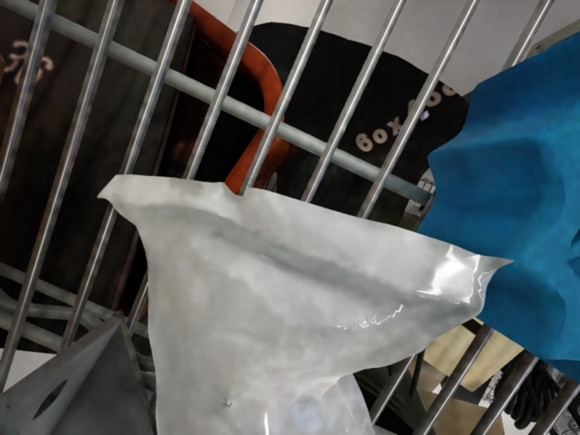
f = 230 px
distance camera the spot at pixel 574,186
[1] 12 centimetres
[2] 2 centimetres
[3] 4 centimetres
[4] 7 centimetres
3
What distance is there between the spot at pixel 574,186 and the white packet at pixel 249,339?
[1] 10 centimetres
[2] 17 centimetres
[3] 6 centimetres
3
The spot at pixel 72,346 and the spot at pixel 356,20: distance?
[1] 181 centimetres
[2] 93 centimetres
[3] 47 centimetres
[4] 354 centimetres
2
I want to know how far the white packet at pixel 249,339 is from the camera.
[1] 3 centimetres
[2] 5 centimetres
2
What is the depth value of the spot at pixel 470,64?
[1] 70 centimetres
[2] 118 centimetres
1
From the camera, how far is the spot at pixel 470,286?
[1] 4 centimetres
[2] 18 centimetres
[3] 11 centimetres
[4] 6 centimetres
1
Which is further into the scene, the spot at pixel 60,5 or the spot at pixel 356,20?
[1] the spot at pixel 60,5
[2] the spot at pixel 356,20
2
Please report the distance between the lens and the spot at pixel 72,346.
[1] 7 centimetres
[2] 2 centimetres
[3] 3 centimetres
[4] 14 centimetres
1
